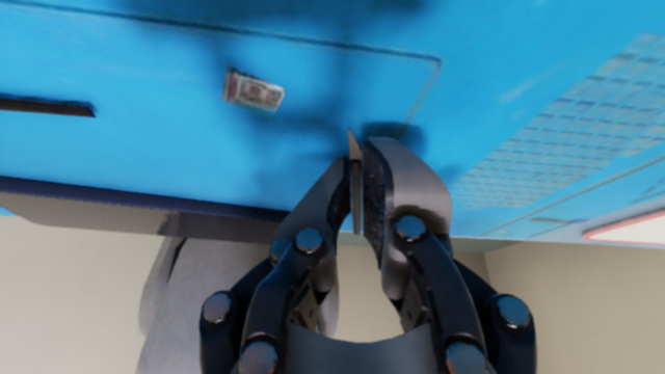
The real-world distance between the white red-edged slab near [628, 229] and the tiny rectangular component near [248, 85] is approximately 30.4 centimeters.
Looking through the camera, the tiny rectangular component near [248, 85] is about 8.9 centimeters away.
Of the spot at pixel [310, 359] and the white red-edged slab near [628, 229], the more distant from the viewpoint is the white red-edged slab near [628, 229].
The spot at pixel [491, 50] has a depth from the camera of 7.9 centimeters.
The distance between the lens and the spot at pixel [152, 304] is 33.2 centimeters.
